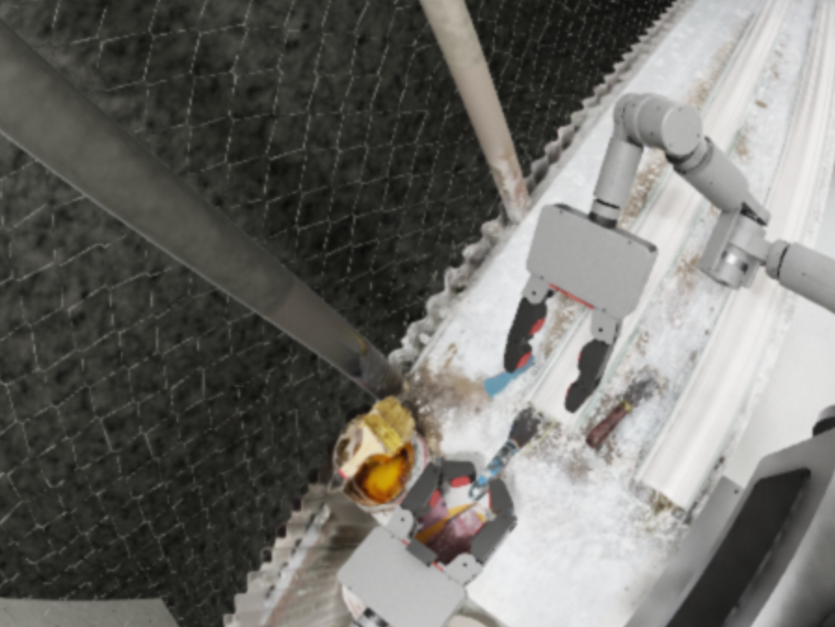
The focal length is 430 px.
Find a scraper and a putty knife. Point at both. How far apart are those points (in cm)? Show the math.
Scraper: at (646, 384), depth ≈ 77.2 cm
Putty knife: at (530, 421), depth ≈ 72.2 cm
Offset across the image ≈ 23.6 cm
Depth offset = 77.2 − 72.2 = 5.0 cm
Straight-line distance = √(offset across the image² + depth offset²) = √(23.6² + 5.0²) = 24.1 cm
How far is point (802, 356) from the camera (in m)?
1.429
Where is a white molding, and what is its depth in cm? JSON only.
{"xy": [681, 462], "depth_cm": 68.9}
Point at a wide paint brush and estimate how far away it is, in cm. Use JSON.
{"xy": [393, 426], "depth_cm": 79.6}
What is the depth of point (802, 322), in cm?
146.4
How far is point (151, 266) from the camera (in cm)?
125.0
